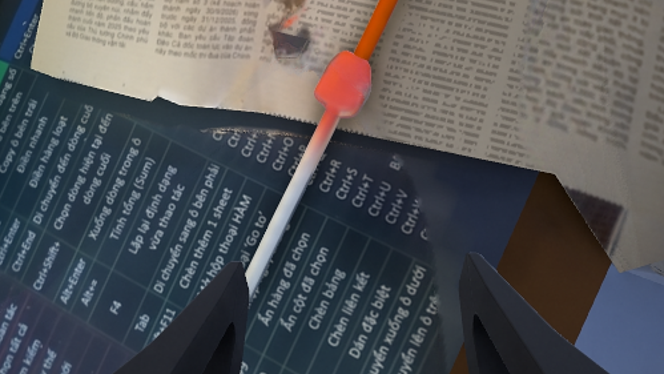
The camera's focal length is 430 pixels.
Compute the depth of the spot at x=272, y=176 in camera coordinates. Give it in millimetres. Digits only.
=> 229
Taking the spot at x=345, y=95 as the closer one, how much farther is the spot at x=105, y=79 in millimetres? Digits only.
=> 39
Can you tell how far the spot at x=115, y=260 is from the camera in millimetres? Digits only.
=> 243
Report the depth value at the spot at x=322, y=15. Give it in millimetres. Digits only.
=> 214
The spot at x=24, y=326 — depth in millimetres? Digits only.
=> 250
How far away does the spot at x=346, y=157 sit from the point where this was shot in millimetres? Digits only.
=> 222
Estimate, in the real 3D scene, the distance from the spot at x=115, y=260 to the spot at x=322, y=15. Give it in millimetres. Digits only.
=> 171
